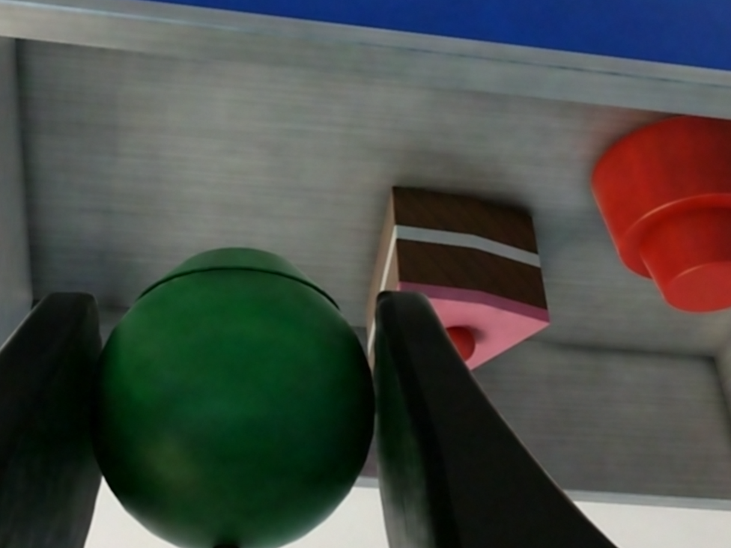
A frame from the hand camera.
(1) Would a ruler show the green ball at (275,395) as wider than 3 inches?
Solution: no
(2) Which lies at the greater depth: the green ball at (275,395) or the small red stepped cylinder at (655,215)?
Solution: small red stepped cylinder
